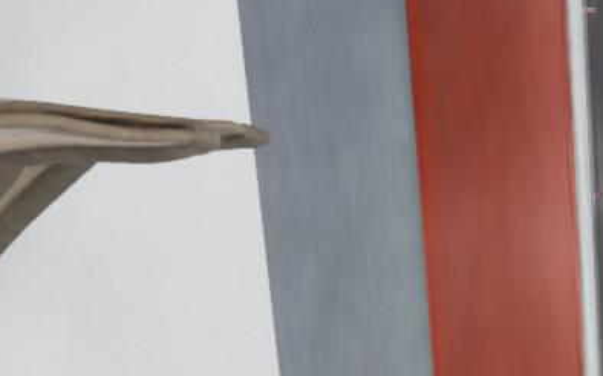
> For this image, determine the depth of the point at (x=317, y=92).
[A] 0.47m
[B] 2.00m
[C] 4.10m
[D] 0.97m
B
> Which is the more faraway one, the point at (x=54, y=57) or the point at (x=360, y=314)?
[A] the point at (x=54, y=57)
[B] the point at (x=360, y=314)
B
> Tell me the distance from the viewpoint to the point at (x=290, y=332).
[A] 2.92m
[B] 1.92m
B
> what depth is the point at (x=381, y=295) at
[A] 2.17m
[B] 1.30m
A
